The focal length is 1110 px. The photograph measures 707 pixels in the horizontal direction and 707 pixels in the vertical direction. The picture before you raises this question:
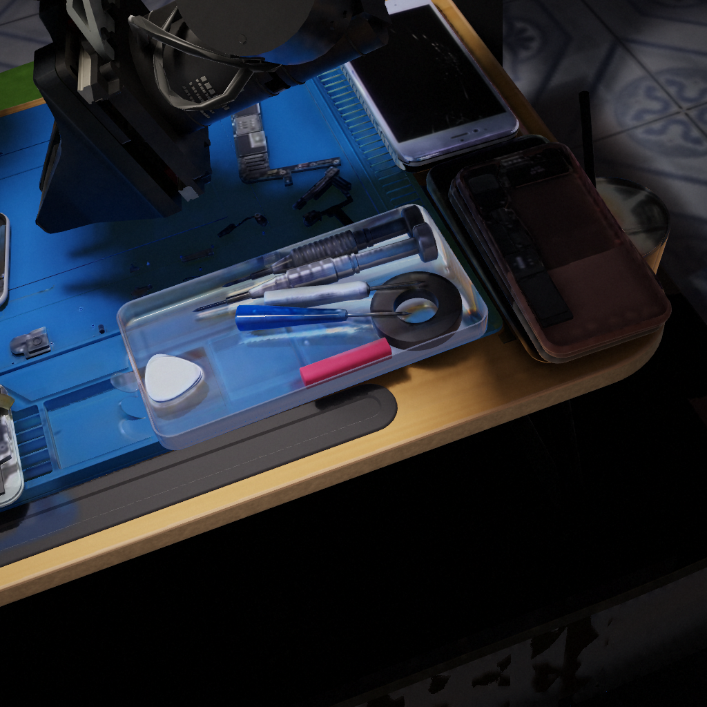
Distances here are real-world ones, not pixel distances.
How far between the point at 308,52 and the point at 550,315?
182 millimetres

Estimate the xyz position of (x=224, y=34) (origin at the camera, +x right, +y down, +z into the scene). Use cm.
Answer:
(-4.8, -11.8, 41.2)

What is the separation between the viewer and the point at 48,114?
28.40 inches

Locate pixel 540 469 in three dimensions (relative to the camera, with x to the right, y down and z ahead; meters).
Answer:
(0.139, 0.086, 0.820)

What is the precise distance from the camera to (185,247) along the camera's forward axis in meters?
0.635

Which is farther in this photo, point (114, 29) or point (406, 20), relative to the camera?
point (406, 20)

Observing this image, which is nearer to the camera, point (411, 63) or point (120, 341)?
point (120, 341)

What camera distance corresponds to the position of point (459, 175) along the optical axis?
0.608 meters

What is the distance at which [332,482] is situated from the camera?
54.3cm

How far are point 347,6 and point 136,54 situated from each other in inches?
4.22

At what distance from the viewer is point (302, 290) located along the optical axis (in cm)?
57.6

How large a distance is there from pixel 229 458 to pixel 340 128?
242mm

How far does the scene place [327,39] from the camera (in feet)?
1.459

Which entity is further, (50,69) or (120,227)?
(120,227)

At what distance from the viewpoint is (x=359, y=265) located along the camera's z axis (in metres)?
0.583

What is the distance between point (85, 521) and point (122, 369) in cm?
8.4

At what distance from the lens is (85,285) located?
62.4 cm
